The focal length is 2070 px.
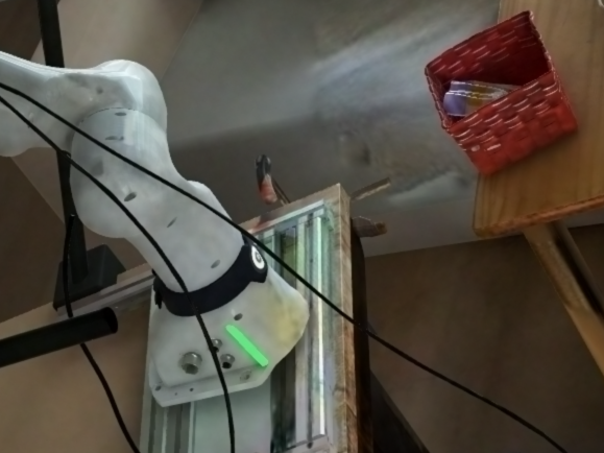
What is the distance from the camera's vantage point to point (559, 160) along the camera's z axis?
2189 mm

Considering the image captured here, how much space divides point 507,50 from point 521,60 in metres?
0.020

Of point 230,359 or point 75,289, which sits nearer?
point 230,359

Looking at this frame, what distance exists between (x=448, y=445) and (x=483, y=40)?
1219 mm

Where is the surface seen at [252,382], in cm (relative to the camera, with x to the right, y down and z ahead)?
(-5.9, 18.8, 250.4)

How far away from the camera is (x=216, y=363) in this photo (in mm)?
2198

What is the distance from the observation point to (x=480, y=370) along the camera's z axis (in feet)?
11.279

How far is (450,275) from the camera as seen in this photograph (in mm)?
3644

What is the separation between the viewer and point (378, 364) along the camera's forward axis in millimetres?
3572

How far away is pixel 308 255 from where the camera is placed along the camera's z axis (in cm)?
268.2

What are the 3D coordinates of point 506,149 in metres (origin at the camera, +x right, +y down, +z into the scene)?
(0.218, -0.082, 2.207)

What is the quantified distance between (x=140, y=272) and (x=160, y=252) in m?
0.686

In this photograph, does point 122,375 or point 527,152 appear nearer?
point 527,152

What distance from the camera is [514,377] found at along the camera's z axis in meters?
3.386

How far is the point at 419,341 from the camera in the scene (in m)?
3.561

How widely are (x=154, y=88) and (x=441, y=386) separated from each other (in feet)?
3.926

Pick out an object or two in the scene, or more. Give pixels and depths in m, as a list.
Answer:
- red basket [523,52]: 2.282 m

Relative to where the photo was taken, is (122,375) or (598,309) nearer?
(598,309)
